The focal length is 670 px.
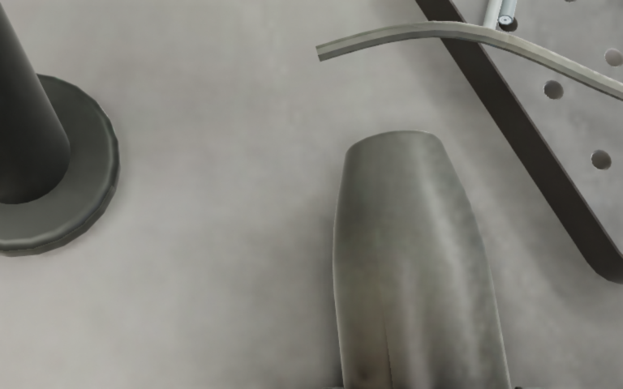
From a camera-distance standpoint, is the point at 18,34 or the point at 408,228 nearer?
the point at 408,228

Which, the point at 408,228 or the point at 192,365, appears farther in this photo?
the point at 192,365

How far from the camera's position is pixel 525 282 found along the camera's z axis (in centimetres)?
20.1

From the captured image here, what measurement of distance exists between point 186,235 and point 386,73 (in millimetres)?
82

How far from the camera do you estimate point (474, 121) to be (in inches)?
8.43

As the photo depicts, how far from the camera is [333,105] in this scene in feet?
0.681

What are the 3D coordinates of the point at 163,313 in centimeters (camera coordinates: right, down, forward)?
(-4.0, 3.2, 18.2)

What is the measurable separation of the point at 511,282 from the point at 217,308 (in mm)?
87

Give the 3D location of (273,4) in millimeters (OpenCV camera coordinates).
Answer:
(-12, -61, 214)

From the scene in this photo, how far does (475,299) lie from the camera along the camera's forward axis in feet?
0.490

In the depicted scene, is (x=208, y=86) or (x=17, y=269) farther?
(x=208, y=86)

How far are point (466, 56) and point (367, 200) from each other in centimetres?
8.0

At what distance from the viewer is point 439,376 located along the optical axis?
0.465 feet

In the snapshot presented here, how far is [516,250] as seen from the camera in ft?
0.668

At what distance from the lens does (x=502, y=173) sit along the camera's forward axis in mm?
210

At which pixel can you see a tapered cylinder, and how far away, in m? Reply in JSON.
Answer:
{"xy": [417, 331], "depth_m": 0.144}

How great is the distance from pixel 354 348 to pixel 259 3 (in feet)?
0.383

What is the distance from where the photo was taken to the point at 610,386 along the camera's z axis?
0.644ft
